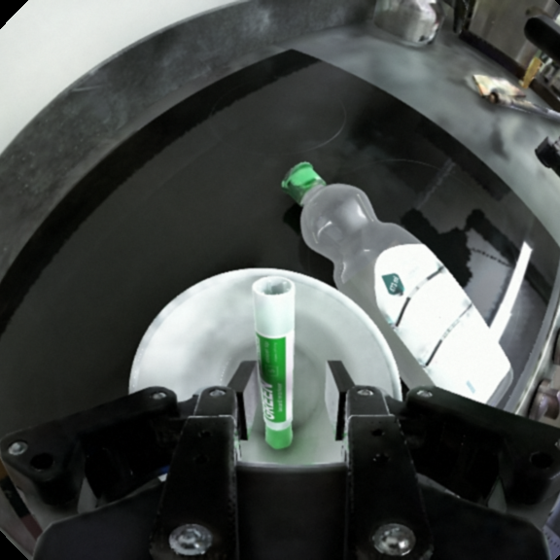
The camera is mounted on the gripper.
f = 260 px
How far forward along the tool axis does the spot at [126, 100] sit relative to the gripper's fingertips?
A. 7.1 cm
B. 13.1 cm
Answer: B
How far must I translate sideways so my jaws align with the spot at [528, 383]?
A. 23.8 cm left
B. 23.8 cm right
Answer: B
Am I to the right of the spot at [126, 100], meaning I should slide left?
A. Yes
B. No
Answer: A
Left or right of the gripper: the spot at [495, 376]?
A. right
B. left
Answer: A
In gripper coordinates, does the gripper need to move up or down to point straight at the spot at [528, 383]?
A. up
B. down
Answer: B
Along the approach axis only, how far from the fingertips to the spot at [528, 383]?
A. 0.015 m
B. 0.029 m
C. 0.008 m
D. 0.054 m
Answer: D
